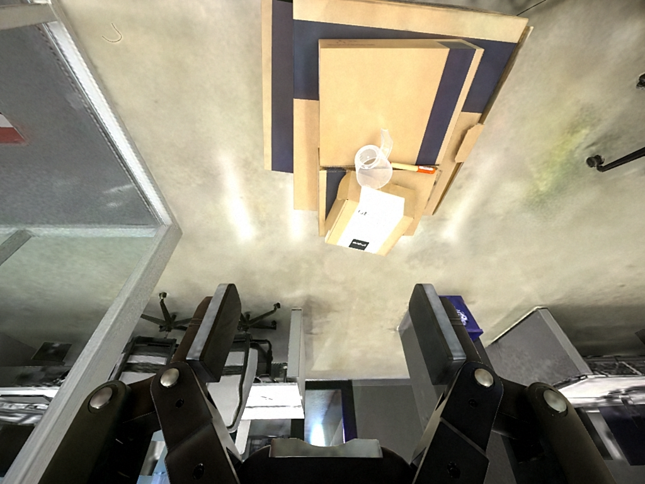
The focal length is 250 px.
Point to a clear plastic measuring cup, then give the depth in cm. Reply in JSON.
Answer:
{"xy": [366, 163], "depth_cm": 64.1}

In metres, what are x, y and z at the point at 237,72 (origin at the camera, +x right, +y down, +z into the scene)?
(-0.370, -0.741, 1.095)

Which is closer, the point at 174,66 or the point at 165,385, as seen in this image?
the point at 165,385

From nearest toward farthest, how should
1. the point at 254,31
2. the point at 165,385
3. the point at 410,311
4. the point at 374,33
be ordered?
the point at 165,385 → the point at 410,311 → the point at 374,33 → the point at 254,31

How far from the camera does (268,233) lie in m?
1.81

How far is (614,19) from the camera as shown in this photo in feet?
3.24

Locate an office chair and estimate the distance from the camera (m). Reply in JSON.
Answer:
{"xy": [601, 169], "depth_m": 1.366}

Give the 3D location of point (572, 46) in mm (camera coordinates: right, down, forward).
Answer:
(1047, -818, 1049)

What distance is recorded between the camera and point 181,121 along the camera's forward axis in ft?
4.07

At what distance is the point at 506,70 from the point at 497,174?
42.20 inches

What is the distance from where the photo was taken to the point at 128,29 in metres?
0.99

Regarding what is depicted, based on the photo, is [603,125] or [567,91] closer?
[567,91]

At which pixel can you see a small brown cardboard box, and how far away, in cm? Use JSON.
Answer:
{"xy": [380, 222], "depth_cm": 67.4}

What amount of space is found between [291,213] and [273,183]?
24.9 cm

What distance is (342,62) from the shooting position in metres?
0.49

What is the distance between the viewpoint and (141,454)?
0.274ft

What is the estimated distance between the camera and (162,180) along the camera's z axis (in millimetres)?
1482

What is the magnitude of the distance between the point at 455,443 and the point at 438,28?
73.4 cm

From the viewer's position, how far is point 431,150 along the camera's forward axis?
62.6 centimetres

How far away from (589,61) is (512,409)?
5.611 feet
